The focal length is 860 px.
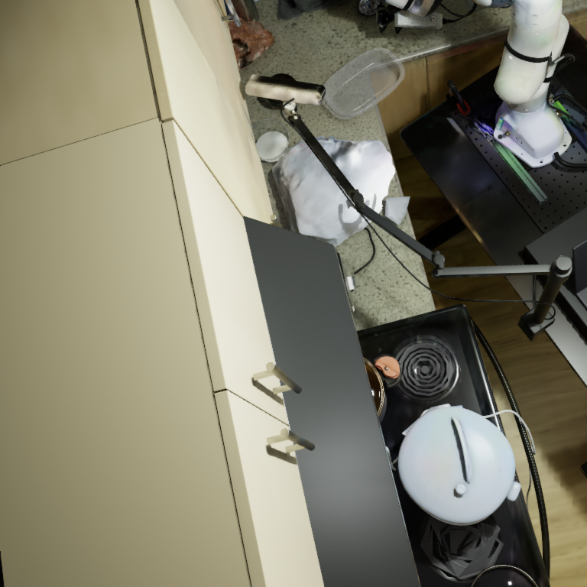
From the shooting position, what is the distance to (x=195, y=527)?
3.175ft

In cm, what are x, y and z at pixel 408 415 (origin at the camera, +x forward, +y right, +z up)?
(225.3, 30.1, -31.9)

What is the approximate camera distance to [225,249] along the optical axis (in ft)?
4.03

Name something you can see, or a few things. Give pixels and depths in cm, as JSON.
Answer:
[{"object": "clear food container", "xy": [360, 73], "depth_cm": 258.7}, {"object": "orange pot handle", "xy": [385, 363], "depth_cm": 213.9}, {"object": "white lidded pot", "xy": [462, 474], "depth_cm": 192.9}, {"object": "black curved rod", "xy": [545, 551], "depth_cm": 217.3}]

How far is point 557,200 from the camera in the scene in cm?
237.3

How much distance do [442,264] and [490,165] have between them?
0.71 meters

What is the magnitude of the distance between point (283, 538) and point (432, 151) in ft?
5.35

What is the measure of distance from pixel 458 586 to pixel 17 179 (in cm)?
152.7

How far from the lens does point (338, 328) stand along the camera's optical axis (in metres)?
1.48

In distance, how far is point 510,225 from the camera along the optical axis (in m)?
2.39

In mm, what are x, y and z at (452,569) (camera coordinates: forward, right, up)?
(2125, 394, -683)

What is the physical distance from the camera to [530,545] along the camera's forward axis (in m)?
2.11

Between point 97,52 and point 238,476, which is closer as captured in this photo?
point 238,476

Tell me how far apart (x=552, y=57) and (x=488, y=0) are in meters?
0.33

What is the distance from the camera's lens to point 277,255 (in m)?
1.47

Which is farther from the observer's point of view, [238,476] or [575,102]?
[575,102]

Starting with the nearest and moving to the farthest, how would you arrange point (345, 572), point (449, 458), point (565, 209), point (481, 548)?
point (345, 572), point (449, 458), point (481, 548), point (565, 209)

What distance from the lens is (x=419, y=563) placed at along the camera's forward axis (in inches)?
84.72
